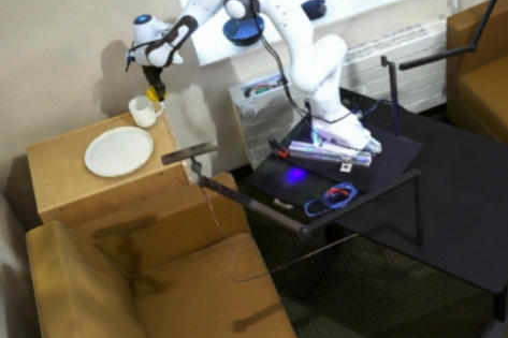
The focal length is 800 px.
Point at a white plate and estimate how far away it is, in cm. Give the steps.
Location: (126, 142)
Opposite edges: (88, 167), (150, 136)
Size in the image = √((150 − 88)² + (167 − 136)²) = 69 px
True size ≈ 26.2 cm
Distance from the camera = focal length × true size ÷ size in the image = 800 × 26.2 ÷ 69 = 303.8 cm
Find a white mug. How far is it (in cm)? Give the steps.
Location: (140, 112)
Opposite edges: (129, 105), (156, 116)
Size in the image = √((156 − 129)² + (116 − 105)²) = 29 px
True size ≈ 11.4 cm
Distance from the camera = focal length × true size ÷ size in the image = 800 × 11.4 ÷ 29 = 314.5 cm
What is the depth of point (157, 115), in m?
3.186
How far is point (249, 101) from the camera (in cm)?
342.7
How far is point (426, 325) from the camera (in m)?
3.291
